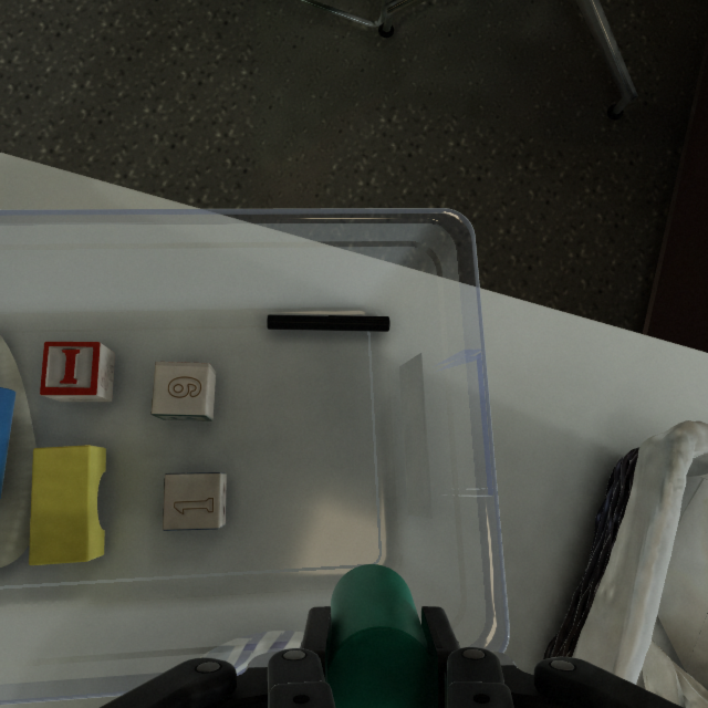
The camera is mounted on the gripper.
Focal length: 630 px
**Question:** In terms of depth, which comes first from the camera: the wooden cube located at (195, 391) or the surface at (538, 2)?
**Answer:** The wooden cube located at (195, 391)

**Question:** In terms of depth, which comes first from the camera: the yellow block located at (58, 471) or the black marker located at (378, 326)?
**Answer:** The yellow block

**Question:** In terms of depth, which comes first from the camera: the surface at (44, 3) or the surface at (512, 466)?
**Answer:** The surface at (512, 466)

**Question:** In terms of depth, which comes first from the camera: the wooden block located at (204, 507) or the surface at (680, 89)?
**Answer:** The wooden block located at (204, 507)

